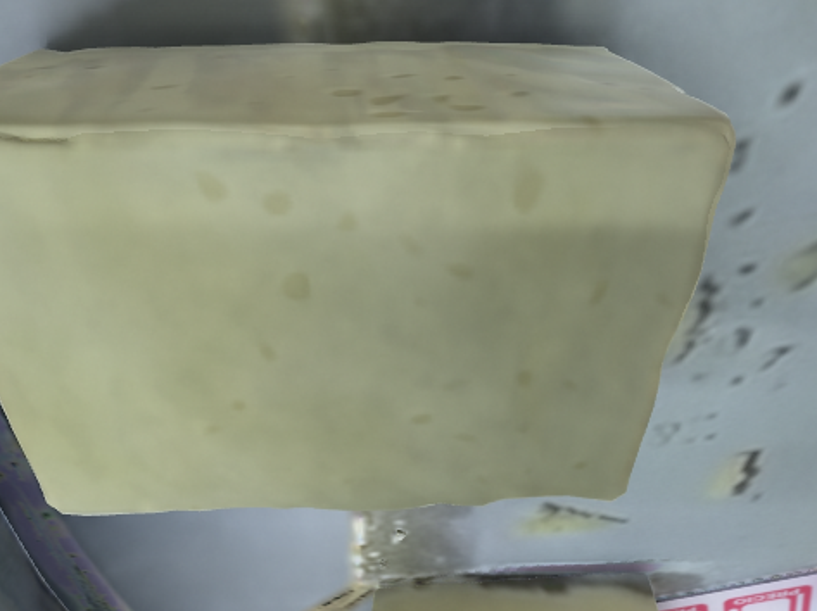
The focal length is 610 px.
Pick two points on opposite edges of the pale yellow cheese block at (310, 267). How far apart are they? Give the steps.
True span ~ 7.9 cm
Opposite edges: (307, 43), (315, 508)
Span in pixels = sqrt((315 - 307)**2 + (508 - 43)**2) = 465 px
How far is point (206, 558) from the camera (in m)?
0.22
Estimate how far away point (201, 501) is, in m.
0.11
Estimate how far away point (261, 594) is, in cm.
23.8
